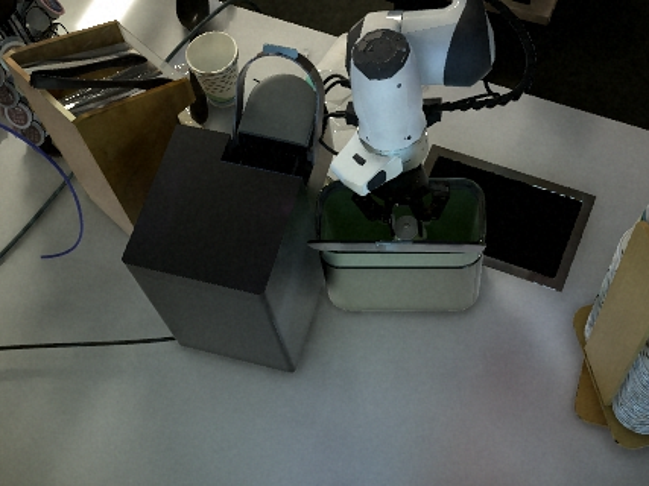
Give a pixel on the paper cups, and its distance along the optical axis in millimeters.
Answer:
(218, 96), 1727 millimeters

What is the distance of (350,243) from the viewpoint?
1.266 m

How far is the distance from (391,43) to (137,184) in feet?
1.661

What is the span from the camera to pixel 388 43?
116.4cm

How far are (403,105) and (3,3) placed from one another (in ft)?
2.240

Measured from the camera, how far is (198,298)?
132.5 cm

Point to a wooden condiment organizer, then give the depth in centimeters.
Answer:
(120,172), 143.1 centimeters

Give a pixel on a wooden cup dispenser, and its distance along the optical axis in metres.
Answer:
[645,266], 1.110 metres

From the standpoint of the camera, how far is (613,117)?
2691 mm

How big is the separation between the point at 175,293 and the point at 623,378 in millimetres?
615

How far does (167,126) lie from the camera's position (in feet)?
4.744

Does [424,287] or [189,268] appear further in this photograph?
[424,287]

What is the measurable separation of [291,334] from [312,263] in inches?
4.56

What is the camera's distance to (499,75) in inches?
109.64

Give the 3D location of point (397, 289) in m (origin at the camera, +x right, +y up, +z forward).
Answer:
(0.110, -0.070, 1.483)

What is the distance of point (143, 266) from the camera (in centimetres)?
127.5

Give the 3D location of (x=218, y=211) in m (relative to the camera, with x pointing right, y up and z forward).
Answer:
(-0.142, 0.041, 1.301)

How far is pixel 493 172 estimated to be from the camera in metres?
1.658

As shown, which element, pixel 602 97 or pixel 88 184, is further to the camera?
pixel 602 97

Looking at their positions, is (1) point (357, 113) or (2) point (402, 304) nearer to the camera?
(1) point (357, 113)
